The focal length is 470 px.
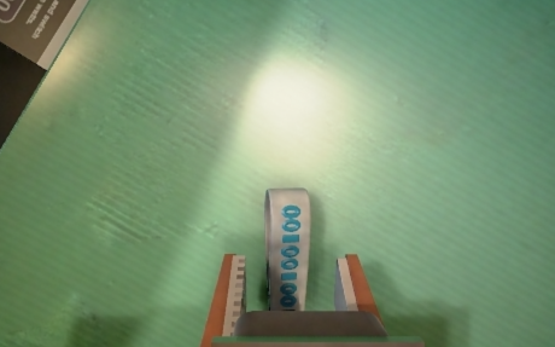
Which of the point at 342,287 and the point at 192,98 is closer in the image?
the point at 342,287

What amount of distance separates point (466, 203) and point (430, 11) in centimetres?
7.6

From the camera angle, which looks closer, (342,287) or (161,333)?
(342,287)

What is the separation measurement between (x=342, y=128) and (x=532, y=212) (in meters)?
0.08

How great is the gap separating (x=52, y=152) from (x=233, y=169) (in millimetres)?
68

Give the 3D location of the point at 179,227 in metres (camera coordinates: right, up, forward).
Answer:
(-0.039, -0.021, 0.184)

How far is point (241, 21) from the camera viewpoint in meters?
0.18

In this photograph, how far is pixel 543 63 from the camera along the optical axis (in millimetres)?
184

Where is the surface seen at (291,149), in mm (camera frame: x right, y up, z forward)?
(5, 9, 185)

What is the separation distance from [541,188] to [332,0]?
0.356 feet

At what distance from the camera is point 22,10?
180mm

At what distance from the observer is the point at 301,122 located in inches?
7.28

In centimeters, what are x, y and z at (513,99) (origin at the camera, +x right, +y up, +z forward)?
(9.1, 2.8, 18.4)

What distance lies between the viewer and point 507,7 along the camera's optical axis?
0.18 meters

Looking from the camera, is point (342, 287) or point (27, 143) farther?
point (27, 143)

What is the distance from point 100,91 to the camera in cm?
17.9

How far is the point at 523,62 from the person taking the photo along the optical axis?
0.18 meters

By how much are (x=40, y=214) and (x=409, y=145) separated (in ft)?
0.47

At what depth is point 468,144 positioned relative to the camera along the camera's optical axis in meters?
0.18

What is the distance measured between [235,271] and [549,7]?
0.15 metres

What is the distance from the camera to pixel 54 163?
17.8 cm
